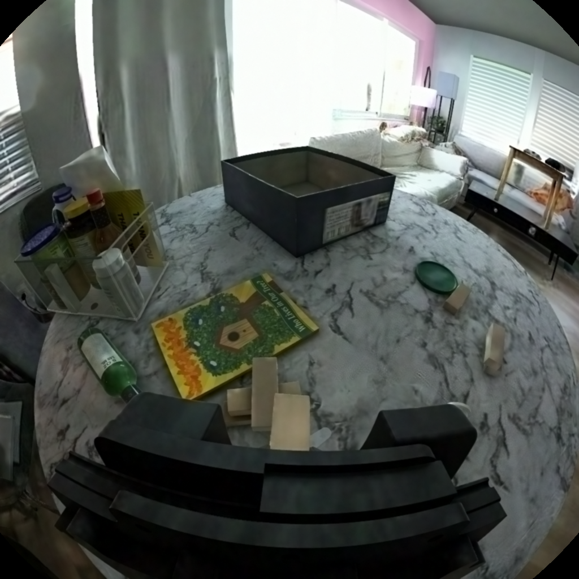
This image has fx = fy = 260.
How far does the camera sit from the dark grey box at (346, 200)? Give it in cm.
44.3 centimeters.
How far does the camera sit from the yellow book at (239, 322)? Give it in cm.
34.1 centimeters.
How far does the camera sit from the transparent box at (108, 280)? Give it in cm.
28.4 centimeters.
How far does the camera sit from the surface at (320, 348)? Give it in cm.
32.4 centimeters.
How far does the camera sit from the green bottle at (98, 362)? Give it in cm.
24.0 centimeters.
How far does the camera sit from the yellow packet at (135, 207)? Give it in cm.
35.2 centimeters.
